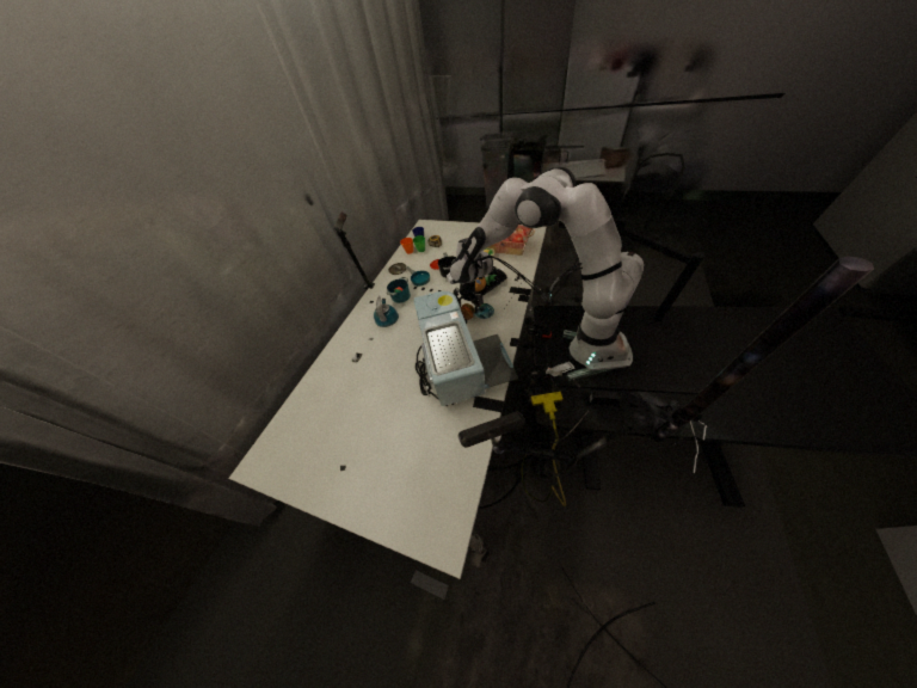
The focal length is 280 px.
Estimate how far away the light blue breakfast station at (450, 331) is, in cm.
119.0
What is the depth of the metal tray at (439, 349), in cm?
102.4
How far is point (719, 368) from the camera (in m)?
1.039
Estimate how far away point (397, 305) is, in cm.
150.8
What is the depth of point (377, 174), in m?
1.967
